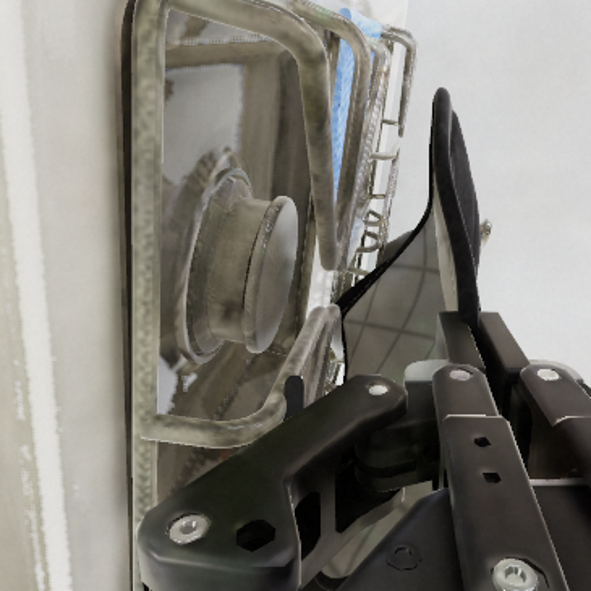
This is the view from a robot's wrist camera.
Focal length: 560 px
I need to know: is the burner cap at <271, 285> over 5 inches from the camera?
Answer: Yep
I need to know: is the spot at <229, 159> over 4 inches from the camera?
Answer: Yep
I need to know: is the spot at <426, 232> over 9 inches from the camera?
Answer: Yep
